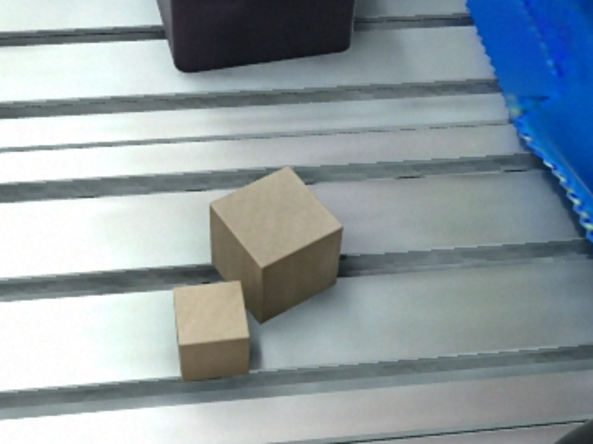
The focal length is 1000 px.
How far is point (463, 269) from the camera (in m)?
0.317
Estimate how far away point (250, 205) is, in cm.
29.3
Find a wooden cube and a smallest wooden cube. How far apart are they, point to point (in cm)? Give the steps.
Wooden cube: at (286, 226), depth ≈ 28.8 cm
Smallest wooden cube: at (217, 334), depth ≈ 27.3 cm
Offset across the image ≈ 3.4 cm
Depth offset = 28.8 - 27.3 = 1.5 cm
Straight-line distance = sqrt(offset across the image^2 + depth offset^2) = sqrt(3.4^2 + 1.5^2) = 3.7 cm
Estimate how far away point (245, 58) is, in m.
0.375
